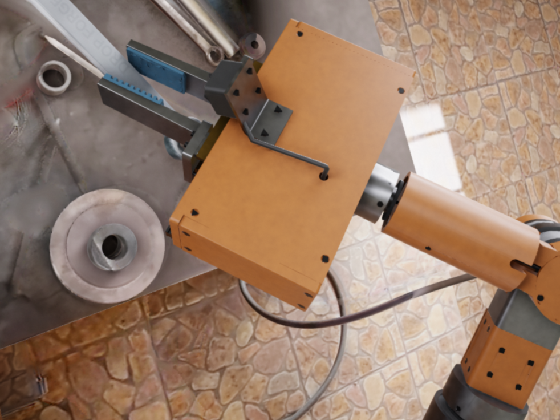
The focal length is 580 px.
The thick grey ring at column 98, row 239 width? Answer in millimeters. 45 mm
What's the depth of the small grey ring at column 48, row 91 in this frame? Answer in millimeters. 561 mm
